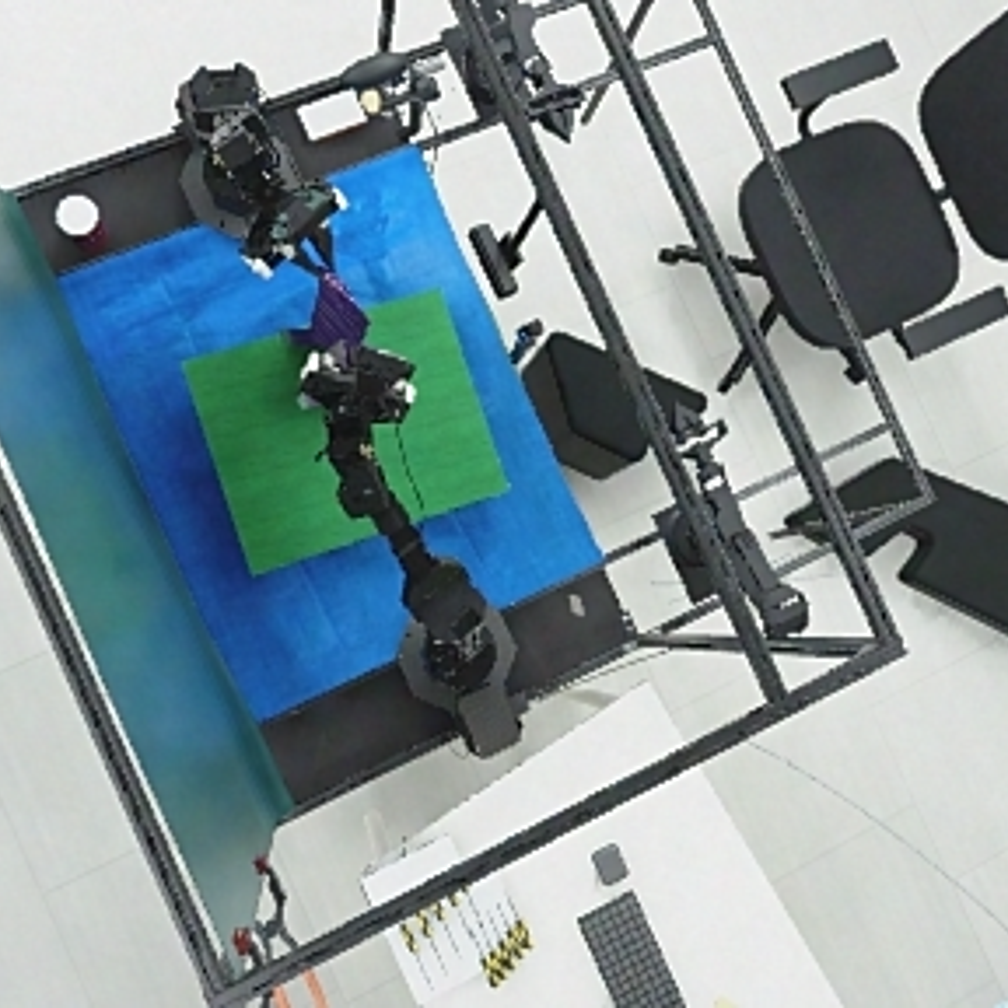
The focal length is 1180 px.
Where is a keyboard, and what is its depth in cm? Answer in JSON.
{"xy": [635, 971], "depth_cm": 217.4}
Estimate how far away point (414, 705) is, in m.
2.144
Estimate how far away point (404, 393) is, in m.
1.645
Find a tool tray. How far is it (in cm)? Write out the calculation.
Position in the image: (488, 901)
Edges: (403, 972), (514, 917)
Span in the image = sqrt((514 - 403)^2 + (972 - 917)^2) = 124 px
Physical span ≈ 21.7 cm
Distance = focal length * physical span / span in the image = 1180 * 21.7 / 124 = 206.5 cm
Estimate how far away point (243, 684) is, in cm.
208.6
